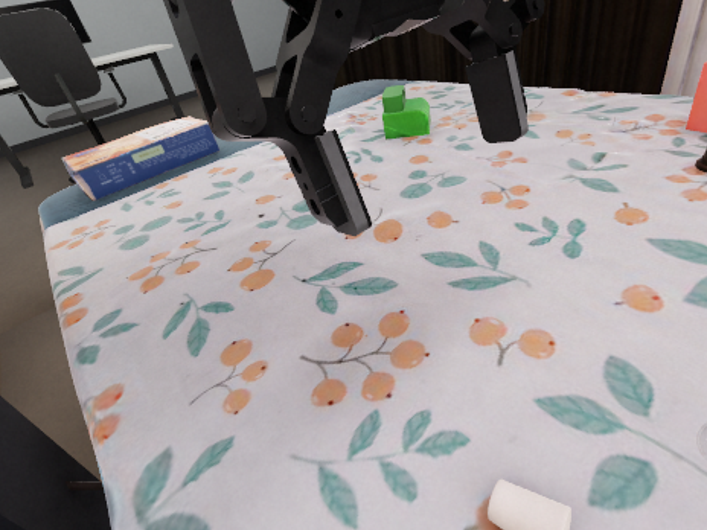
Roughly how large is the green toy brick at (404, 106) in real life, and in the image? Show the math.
Actual size ≈ 7.4 cm
Opposite edges: (402, 85), (408, 137)
Size in pixels = sqrt((408 - 402)^2 + (137 - 85)^2) = 52 px
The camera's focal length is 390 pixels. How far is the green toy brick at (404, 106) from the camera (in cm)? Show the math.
Depth = focal length * actual size / size in pixels = 390 * 7.4 / 52 = 55.5 cm
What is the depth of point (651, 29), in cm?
65.2
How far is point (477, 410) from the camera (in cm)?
20.6
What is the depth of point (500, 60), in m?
0.165
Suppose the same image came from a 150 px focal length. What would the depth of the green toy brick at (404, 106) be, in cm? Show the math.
Depth = focal length * actual size / size in pixels = 150 * 7.4 / 52 = 21.3 cm
